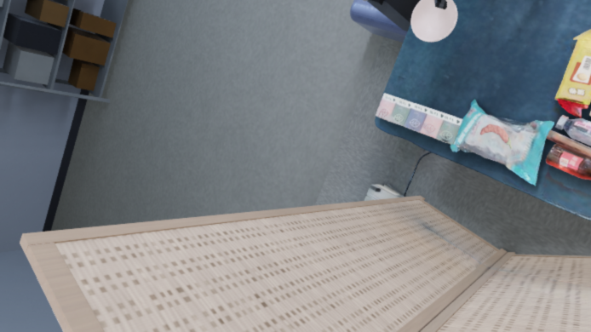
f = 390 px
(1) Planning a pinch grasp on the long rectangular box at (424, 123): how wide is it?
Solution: 3.1 inches
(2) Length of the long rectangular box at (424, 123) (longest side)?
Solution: 10.5 inches
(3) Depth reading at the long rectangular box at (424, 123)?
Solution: 45.7 inches
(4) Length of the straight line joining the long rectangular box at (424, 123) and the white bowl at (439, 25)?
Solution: 11.2 inches
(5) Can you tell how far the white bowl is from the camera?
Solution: 40.6 inches
